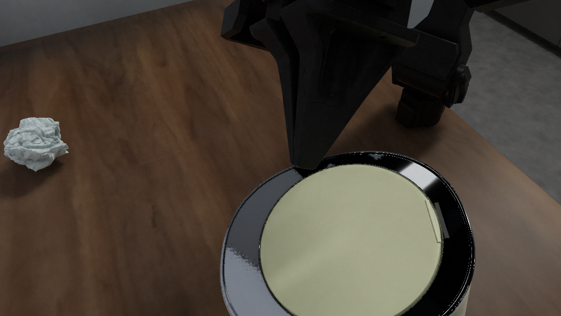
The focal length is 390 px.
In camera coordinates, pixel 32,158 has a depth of 47.4 cm.
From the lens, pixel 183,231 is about 44.7 cm away.
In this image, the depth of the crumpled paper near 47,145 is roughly 48.1 cm.
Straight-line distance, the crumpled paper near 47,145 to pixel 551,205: 60.7 cm.
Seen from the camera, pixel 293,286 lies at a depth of 20.1 cm.
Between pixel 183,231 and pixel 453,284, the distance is 33.1 cm.
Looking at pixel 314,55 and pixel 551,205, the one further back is pixel 551,205.
